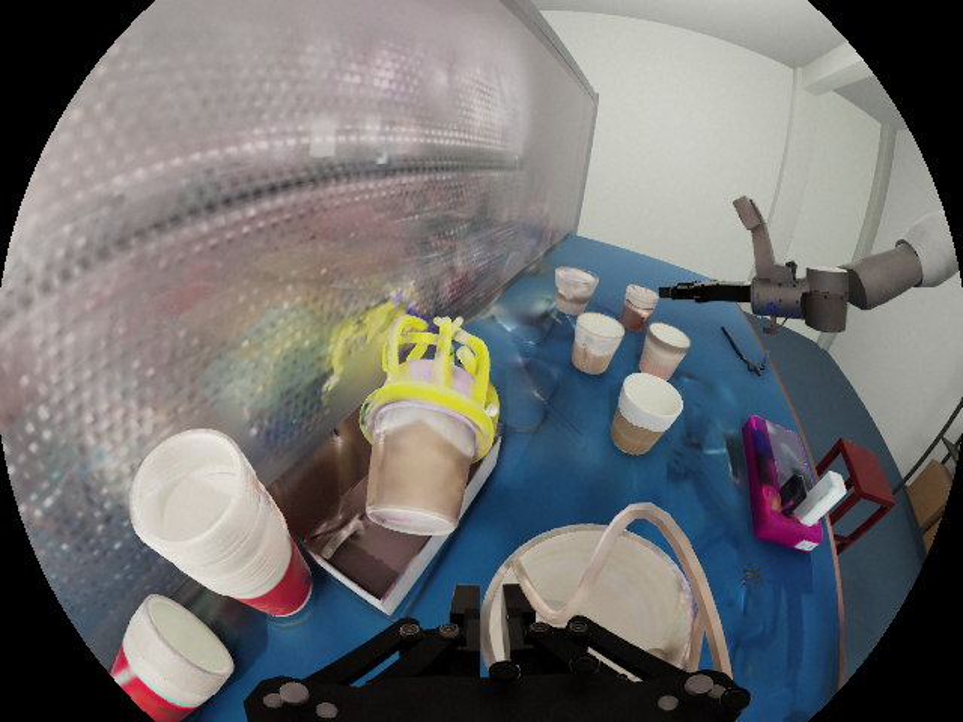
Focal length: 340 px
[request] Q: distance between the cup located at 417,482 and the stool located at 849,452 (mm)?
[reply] 1535mm
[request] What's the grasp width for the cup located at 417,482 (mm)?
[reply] 92mm
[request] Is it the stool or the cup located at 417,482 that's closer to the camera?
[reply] the cup
